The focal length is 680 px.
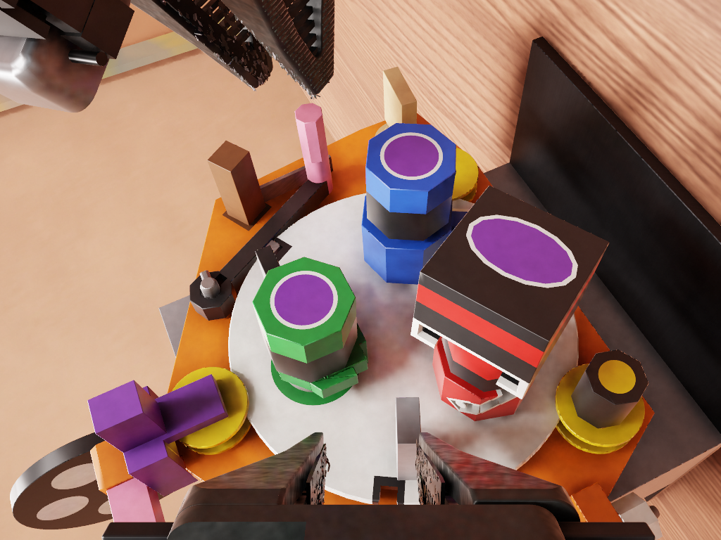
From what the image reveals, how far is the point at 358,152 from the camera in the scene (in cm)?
35.8

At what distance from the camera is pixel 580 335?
295 millimetres

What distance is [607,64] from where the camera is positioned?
296 mm

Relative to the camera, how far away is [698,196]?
275 mm

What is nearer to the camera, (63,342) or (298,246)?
(298,246)

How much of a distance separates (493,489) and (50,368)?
0.685 metres

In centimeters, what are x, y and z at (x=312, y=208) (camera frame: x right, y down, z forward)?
(-2.4, -3.1, 33.6)

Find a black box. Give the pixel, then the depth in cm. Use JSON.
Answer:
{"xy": [488, 288], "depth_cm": 19.7}

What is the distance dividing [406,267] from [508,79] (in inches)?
6.13

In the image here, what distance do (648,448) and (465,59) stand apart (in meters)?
0.251

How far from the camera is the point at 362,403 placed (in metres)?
0.274

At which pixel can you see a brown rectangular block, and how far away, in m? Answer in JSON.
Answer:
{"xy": [230, 159], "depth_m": 0.305}

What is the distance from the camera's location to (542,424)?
0.266 m

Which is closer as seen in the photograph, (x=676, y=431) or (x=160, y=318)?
(x=676, y=431)

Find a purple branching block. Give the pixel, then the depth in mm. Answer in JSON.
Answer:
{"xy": [138, 424], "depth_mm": 247}

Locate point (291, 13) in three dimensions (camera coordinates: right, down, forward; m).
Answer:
(-0.025, -0.094, 0.248)

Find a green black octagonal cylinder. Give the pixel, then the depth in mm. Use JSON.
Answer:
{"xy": [322, 343], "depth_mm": 234}

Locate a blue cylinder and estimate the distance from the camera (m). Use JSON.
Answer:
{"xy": [424, 178], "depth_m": 0.253}

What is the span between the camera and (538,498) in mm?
125

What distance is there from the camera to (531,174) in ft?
1.270

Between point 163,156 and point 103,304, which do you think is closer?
point 103,304

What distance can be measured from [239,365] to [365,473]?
0.070 metres
